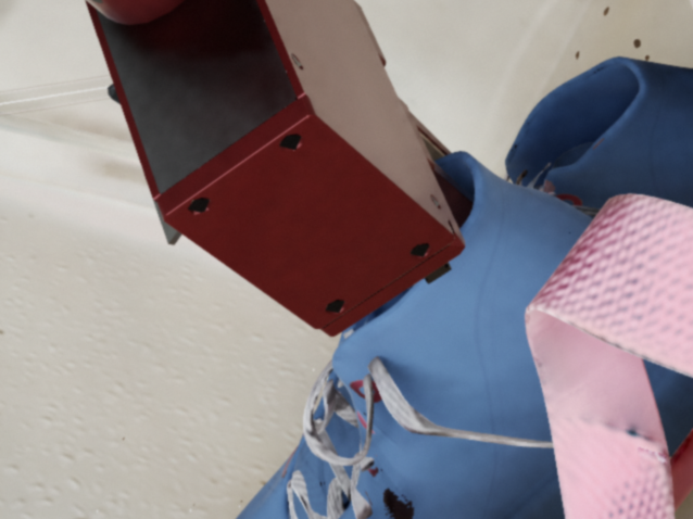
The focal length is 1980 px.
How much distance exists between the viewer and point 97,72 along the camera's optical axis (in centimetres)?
81.9

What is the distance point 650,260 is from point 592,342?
43mm

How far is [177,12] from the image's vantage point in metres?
0.46

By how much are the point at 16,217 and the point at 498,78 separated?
22.7 cm

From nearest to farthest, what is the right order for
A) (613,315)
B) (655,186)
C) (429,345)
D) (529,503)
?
(613,315)
(429,345)
(529,503)
(655,186)

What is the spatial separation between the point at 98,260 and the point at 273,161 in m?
0.40

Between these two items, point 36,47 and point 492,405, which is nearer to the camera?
point 492,405

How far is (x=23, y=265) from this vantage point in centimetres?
79.6

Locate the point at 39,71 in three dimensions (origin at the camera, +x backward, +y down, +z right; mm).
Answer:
(-811, -77, -126)

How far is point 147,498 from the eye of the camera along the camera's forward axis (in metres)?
0.75

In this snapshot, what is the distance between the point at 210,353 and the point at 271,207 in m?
0.38

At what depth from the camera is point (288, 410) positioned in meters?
0.82

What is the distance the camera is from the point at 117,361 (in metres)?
0.79

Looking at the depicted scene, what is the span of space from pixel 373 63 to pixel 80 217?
343mm

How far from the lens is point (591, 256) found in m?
0.36

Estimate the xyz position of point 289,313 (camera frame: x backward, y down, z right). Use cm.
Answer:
(-86.6, 2.4, -2.5)

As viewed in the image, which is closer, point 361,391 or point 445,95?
point 361,391

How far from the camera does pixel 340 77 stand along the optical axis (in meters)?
0.47

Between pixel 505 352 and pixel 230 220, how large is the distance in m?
0.14

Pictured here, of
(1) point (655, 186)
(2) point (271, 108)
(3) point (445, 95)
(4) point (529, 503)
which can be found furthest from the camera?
(3) point (445, 95)

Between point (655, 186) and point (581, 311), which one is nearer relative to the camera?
point (581, 311)

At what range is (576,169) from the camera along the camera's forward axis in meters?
0.69

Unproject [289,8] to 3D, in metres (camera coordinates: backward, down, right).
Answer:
(-0.467, -0.059, -0.013)
